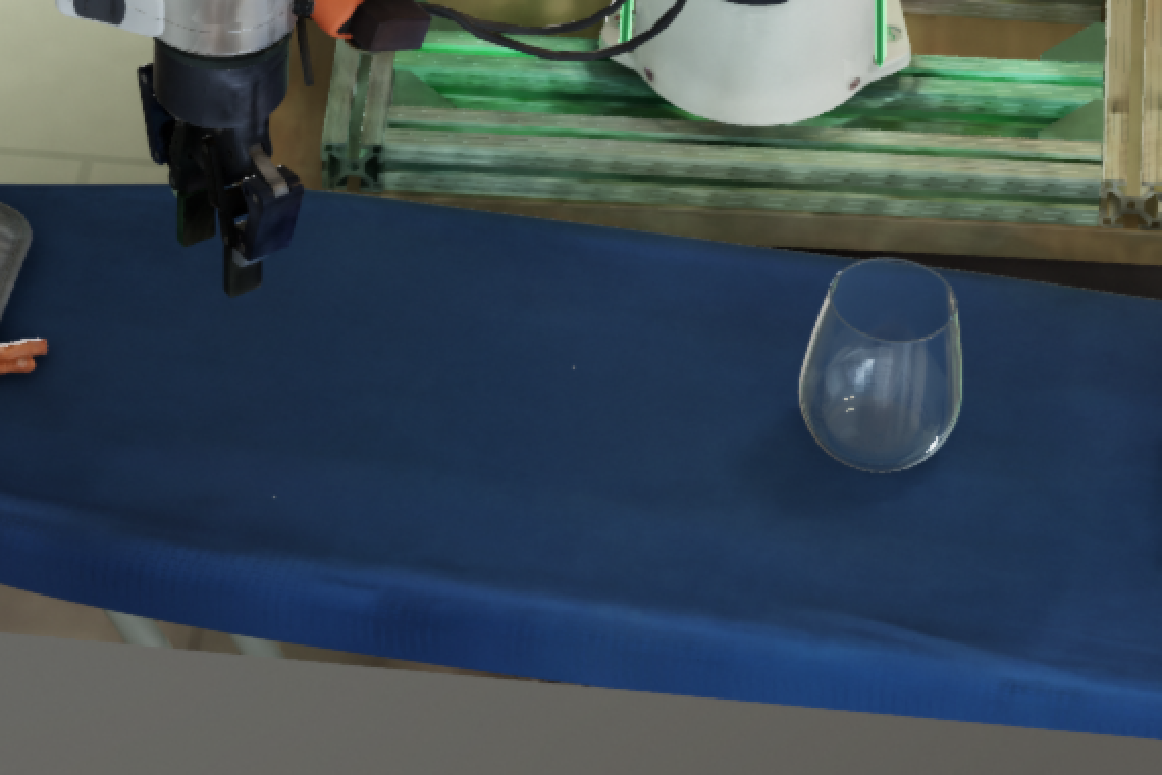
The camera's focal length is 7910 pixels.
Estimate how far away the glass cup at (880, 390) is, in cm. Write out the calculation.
Actual span ≈ 11.9 cm
Edge pixels: (880, 256), (880, 471)
Span in pixels = 471 − 256 = 215 px
Depth = focal length × actual span ÷ span in pixels = 7910 × 11.9 ÷ 215 = 437.8 cm
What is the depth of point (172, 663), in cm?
259.4
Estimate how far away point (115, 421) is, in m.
4.462
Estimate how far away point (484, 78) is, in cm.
480.4
